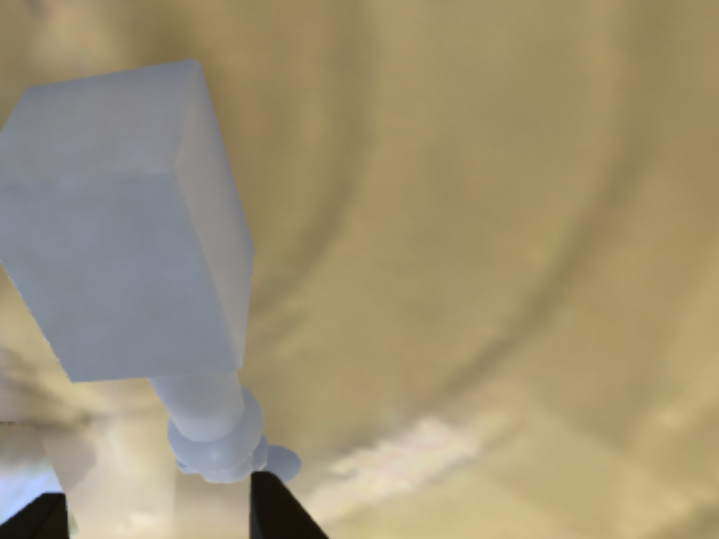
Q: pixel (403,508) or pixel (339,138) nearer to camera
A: pixel (339,138)
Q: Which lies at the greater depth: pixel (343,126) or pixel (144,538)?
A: pixel (144,538)
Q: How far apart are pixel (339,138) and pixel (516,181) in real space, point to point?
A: 0.9 inches
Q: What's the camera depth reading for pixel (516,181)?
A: 3.7 inches
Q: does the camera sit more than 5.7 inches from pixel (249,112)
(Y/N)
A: N
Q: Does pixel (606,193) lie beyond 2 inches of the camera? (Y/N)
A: Y
